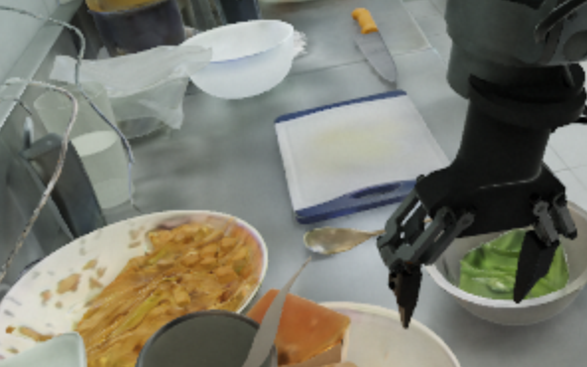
the spot at (60, 298) depth estimate = 79 centimetres
the white cutting board seen at (393, 149) camera depth = 94 centimetres
the spot at (302, 129) z-depth = 104 centimetres
closer to camera (the spot at (159, 30) vs the spot at (387, 352)) = the spot at (387, 352)
camera depth of the spot at (546, 72) = 36 centimetres
camera proximity the spot at (288, 358) vs the spot at (2, 133) = the spot at (288, 358)
direct distance the spot at (2, 133)–the white cutting board seen at (393, 149) = 45 centimetres
